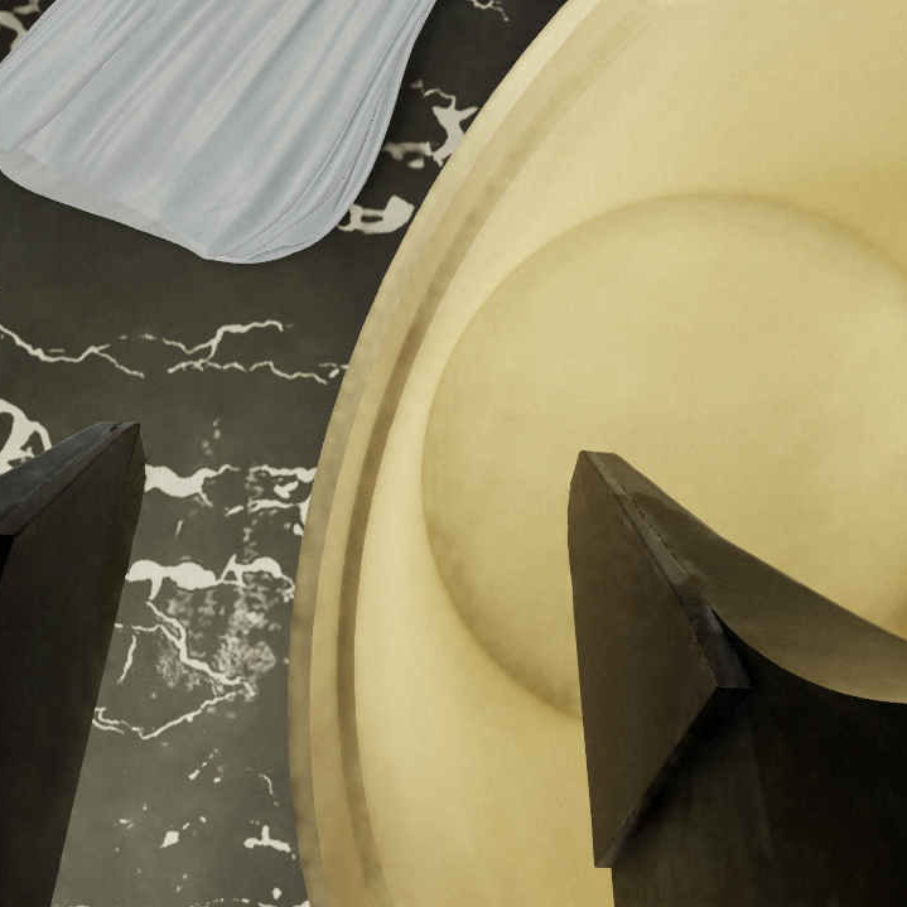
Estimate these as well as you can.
The lateral shift required before the jaws line up with the surface at <471, 702> is 2.4 cm to the right.
Only counting the approach direction, the surface at <729, 514> is forward of the fingertip plane by 11.0 cm.
The lateral offset of the surface at <729, 514> from the gripper fingertips is 11.5 cm to the right.
